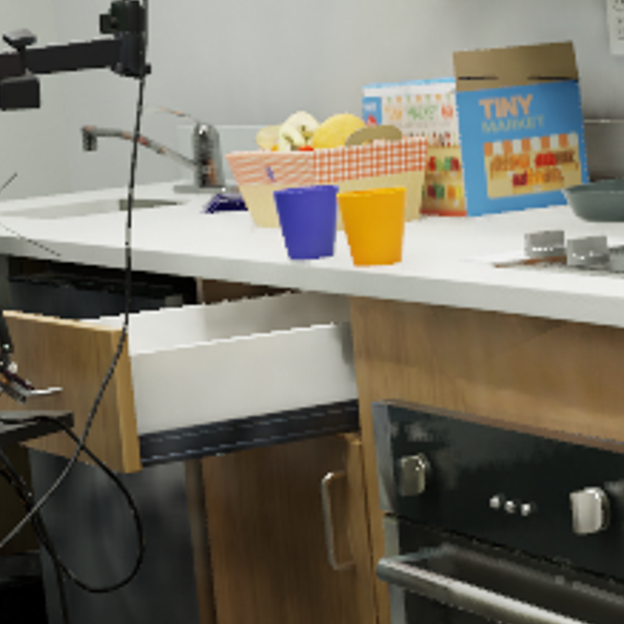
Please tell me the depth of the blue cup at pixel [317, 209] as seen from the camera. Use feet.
The depth of the blue cup at pixel [317, 209] is 9.7 ft.
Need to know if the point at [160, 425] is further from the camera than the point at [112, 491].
no
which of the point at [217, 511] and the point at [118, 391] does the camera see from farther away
Checking the point at [217, 511] against the point at [118, 391], the farther from the camera turns out to be the point at [217, 511].
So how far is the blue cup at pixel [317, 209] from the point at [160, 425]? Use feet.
The distance of the blue cup at pixel [317, 209] from the point at [160, 425] is about 1.0 ft.
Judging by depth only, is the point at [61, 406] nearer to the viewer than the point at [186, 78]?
yes
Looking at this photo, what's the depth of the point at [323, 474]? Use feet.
From where the picture was taken, the point at [323, 474] is about 9.8 ft away.
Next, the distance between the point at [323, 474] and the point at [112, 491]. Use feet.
distance from the point at [323, 474] to the point at [112, 491] is roughly 2.1 ft
